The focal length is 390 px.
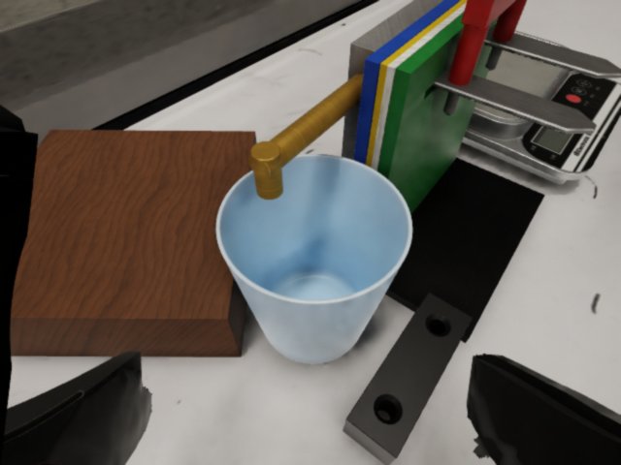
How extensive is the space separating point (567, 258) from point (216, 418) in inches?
8.75

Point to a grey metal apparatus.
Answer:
(449, 244)

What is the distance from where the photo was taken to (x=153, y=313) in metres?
0.168

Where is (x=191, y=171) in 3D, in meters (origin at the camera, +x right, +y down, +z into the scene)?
(-0.068, -0.035, 0.224)

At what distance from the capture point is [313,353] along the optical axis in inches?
7.00

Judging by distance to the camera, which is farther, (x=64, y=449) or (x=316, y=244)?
(x=316, y=244)

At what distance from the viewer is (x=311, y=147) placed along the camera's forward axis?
30.7 centimetres

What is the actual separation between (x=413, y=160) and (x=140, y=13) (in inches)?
8.82

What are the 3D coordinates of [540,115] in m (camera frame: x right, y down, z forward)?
(0.086, -0.044, 0.146)

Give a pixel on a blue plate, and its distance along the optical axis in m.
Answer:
[375,58], 0.140 m

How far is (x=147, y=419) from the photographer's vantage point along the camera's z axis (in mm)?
114

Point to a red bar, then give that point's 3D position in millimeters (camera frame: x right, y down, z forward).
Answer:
(478, 29), at (61, -73, 141)

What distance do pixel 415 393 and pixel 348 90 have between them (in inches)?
5.12

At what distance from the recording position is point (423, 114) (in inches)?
6.65

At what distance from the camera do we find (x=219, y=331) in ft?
0.580

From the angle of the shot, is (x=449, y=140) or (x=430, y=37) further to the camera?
(x=449, y=140)

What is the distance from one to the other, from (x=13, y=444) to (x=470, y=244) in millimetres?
231

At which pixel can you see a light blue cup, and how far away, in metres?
(315, 247), 0.215 metres

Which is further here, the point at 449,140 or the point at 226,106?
the point at 226,106

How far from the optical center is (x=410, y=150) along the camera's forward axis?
0.180 m

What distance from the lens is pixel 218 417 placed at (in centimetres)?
18.4
